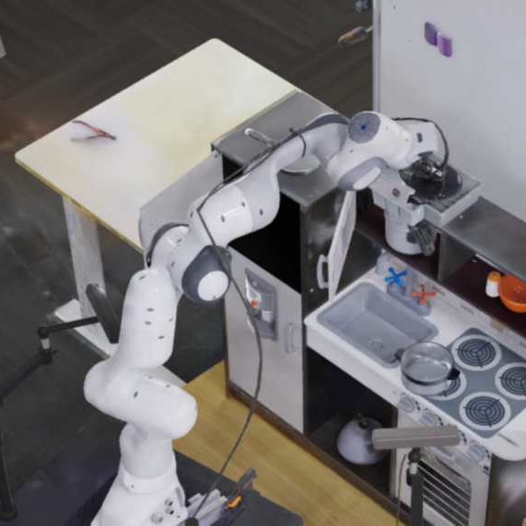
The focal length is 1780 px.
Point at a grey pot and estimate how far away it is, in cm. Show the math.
Position in the image: (436, 377)
Opposite edges: (419, 341), (436, 395)
Size in the image = √((436 − 419)² + (395 − 341)²) = 57 px
True size ≈ 13.5 cm
Depth = focal length × true size / size in the image = 1780 × 13.5 / 57 = 421.6 cm
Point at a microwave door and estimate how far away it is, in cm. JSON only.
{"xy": [343, 228], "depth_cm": 404.3}
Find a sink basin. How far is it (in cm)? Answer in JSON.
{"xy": [381, 315], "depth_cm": 437.9}
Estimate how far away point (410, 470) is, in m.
3.68
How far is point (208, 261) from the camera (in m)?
3.54
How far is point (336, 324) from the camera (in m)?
4.34
